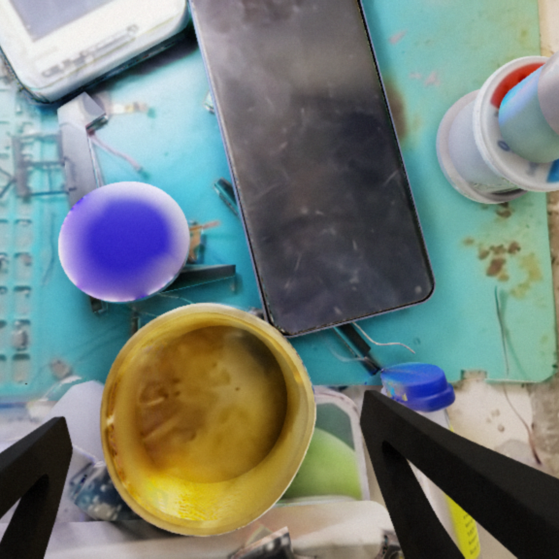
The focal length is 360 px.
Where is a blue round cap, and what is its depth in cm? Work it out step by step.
Position in the image: (104, 261)
Endpoints: (58, 242), (190, 242)
Size in pixels = 190 - 58 = 132 px
Actual size ≈ 5.0 cm
Depth = focal length · actual size / size in pixels = 360 · 5.0 / 132 = 13.6 cm
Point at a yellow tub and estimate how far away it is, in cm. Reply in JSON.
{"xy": [243, 408], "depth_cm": 14.5}
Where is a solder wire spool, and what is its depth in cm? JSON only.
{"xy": [479, 161], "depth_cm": 15.5}
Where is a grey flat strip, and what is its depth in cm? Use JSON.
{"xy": [75, 153], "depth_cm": 15.5}
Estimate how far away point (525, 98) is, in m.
0.133
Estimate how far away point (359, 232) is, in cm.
15.4
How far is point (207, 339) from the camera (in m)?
0.145
